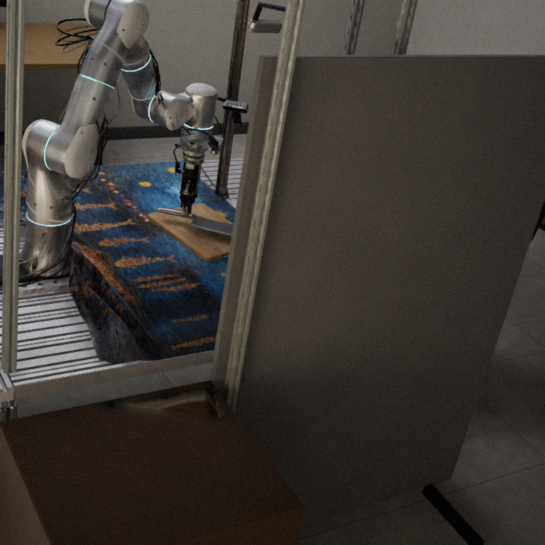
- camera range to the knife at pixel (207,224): 9.7 feet
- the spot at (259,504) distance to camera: 6.6 feet
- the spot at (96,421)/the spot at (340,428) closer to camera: the spot at (96,421)
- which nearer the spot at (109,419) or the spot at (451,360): the spot at (109,419)
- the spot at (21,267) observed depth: 8.4 feet
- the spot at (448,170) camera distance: 8.0 feet
